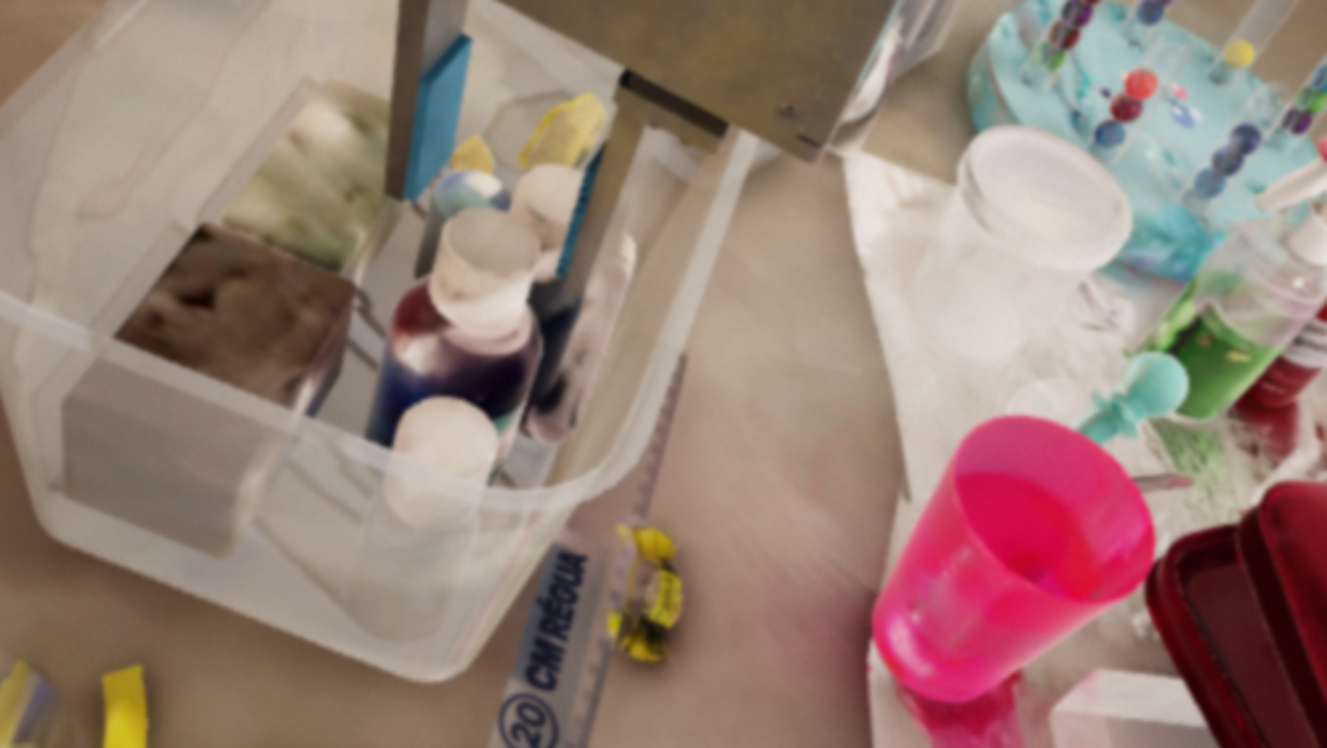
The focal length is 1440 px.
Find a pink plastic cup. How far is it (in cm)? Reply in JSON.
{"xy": [1025, 496], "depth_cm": 46.0}
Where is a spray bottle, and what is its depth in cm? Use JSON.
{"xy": [1235, 312], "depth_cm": 55.4}
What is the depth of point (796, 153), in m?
0.30
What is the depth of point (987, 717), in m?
0.47
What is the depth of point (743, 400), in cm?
53.0
